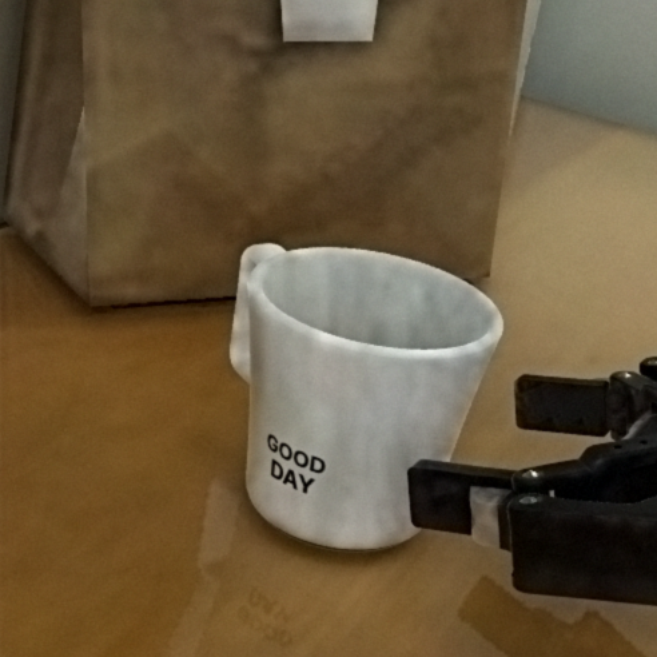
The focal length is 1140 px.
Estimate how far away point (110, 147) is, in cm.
54.4
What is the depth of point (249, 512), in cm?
43.8
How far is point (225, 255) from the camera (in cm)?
59.4
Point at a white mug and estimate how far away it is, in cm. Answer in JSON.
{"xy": [349, 434], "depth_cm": 39.8}
